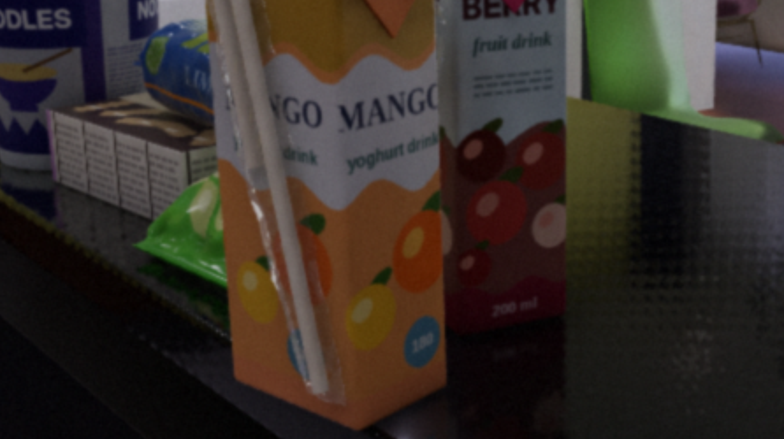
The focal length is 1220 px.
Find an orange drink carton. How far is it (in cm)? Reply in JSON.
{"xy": [283, 35], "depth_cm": 29.7}
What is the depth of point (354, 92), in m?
0.291
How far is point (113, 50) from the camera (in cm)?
55.2
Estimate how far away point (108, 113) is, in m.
0.523
